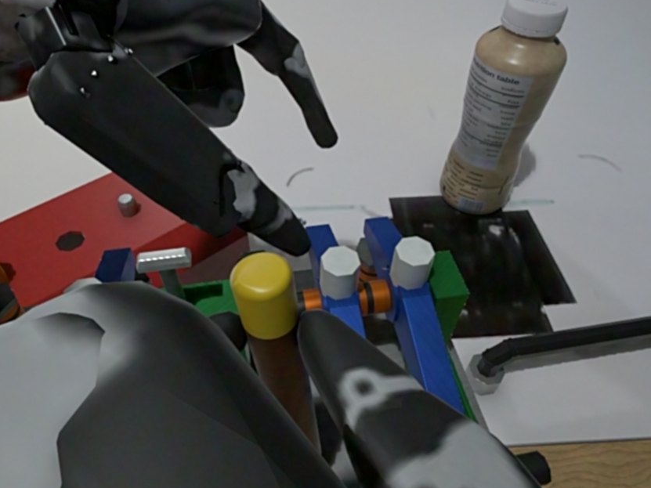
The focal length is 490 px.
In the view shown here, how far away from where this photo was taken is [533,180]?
493 millimetres

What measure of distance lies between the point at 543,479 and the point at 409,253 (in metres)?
0.161

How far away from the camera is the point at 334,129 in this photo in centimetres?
22.6

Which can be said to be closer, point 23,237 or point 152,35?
point 152,35

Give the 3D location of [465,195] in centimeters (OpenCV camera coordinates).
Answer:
(12.5, -4.3, 43.9)

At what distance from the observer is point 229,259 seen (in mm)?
368

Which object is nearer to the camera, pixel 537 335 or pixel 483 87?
pixel 537 335

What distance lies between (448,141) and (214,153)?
1.398 ft

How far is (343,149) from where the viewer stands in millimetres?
517

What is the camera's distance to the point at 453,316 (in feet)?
0.585

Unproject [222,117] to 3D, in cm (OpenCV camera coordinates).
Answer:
(-4.0, -4.9, 18.9)

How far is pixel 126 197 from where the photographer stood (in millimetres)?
339

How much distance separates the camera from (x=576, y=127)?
55.5cm

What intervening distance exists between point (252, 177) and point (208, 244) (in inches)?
7.74

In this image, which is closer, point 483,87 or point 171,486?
point 171,486

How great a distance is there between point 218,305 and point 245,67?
0.525 metres

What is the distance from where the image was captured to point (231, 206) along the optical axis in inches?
6.01
